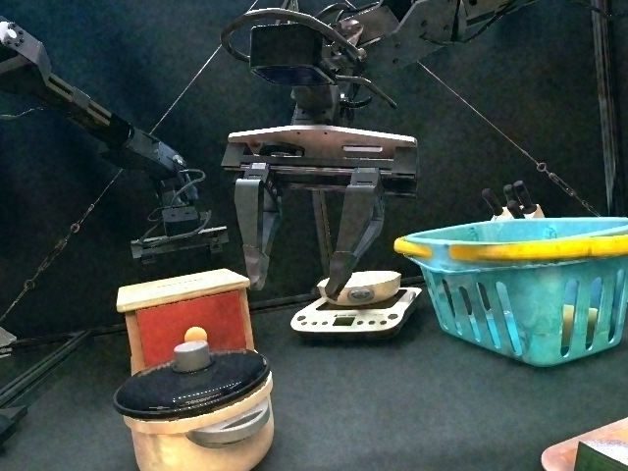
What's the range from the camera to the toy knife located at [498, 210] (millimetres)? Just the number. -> 757
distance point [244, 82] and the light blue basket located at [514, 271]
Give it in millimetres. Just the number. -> 595
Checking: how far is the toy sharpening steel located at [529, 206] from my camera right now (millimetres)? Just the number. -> 718
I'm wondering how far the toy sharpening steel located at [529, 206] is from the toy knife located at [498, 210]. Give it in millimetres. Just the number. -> 51
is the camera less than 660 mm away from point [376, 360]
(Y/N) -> Y
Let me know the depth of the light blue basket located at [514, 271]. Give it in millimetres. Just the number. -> 414
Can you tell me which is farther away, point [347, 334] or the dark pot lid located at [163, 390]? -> point [347, 334]
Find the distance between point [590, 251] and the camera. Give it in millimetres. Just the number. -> 378
